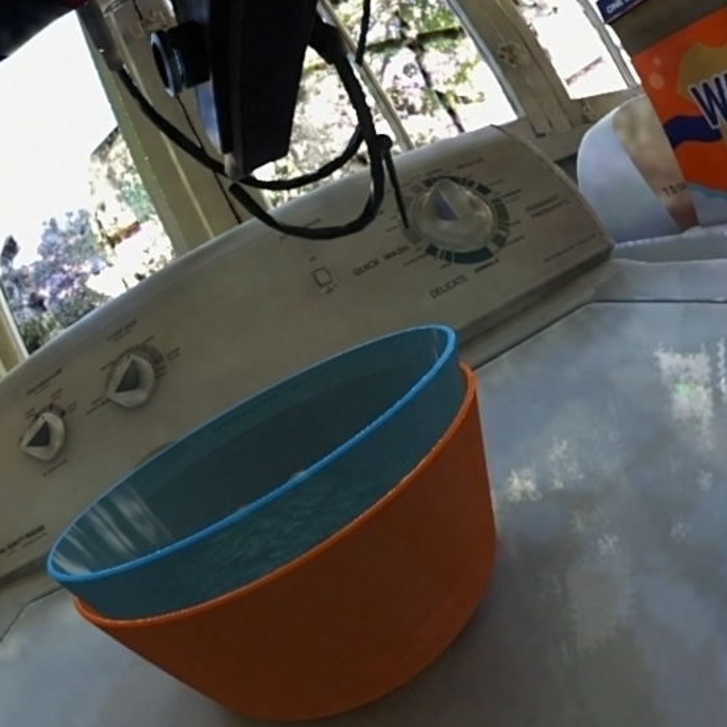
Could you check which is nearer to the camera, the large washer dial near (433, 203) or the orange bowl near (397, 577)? the orange bowl
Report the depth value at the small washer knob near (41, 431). about 270 millimeters
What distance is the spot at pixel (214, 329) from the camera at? about 308 millimeters
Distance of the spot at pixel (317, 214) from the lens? about 350 millimeters
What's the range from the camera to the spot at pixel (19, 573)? about 261 millimeters
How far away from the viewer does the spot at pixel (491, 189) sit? about 344 millimeters
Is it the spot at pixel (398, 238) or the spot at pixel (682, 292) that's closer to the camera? the spot at pixel (682, 292)
